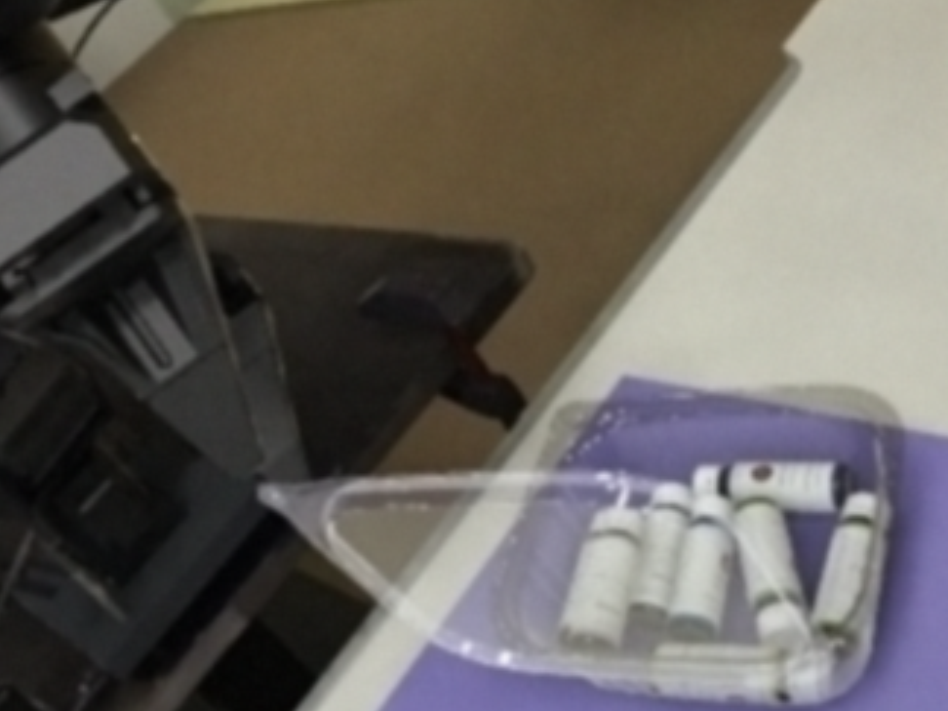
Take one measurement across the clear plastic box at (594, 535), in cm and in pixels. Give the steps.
Physical span: about 24.0 cm
Endpoints: (301, 531), (895, 540)
Apparent span = sqrt((895 - 301)^2 + (540 - 531)^2) = 594 px
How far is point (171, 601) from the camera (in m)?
0.68
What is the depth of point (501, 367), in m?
2.00
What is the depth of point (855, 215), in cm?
71.1
